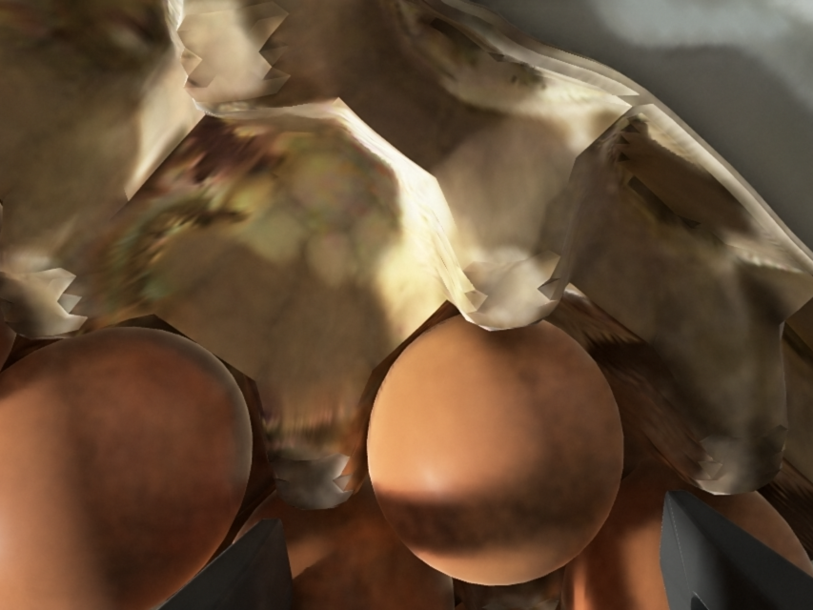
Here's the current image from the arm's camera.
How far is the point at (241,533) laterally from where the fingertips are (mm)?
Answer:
Left by 41 millimetres.
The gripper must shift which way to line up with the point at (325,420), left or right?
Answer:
Left.
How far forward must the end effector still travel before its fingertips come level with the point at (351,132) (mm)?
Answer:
41 millimetres.
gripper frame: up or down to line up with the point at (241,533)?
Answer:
Down.
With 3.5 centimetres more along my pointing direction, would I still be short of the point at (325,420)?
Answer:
Nope.
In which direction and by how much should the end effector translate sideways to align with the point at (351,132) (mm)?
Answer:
Left by 20 millimetres.
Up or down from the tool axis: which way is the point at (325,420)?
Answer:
Up.
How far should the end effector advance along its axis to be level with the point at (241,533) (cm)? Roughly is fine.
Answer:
2 centimetres.
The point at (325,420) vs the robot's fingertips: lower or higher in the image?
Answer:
Higher.
